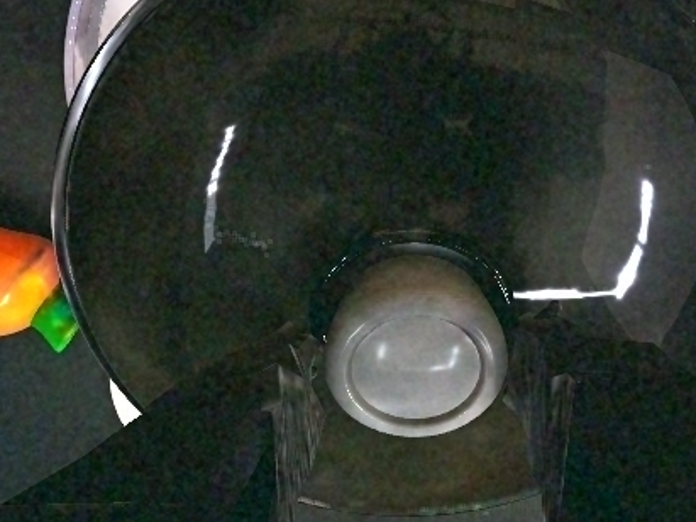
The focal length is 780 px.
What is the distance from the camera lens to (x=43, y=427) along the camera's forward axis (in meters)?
0.297

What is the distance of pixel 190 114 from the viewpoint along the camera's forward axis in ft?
0.363

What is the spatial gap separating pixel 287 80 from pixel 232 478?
2.12 inches

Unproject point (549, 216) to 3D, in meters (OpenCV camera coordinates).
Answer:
(0.030, -0.007, 0.114)

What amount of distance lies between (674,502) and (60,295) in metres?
0.208

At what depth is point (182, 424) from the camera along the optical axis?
83 millimetres

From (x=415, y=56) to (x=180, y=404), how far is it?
0.177 ft

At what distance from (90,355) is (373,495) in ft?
0.524

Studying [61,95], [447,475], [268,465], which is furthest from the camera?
[61,95]

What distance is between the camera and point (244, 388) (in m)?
0.092

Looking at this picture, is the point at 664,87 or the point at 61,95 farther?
the point at 61,95

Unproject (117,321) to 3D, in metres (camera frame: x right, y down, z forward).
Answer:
(-0.038, 0.010, 0.130)

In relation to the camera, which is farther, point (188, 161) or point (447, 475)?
point (447, 475)

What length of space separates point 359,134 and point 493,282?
31 mm

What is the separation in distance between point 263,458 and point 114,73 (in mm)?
58

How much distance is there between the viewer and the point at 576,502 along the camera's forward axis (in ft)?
0.306

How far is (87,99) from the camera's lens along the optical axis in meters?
0.119

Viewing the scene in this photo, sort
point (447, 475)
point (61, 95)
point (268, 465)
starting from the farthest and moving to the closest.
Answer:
point (61, 95), point (447, 475), point (268, 465)

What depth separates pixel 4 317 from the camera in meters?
0.229

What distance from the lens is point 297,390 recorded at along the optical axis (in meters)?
0.100

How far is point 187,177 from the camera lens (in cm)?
11.5

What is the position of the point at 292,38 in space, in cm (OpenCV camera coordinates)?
(-0.7, -3.0, 10.5)
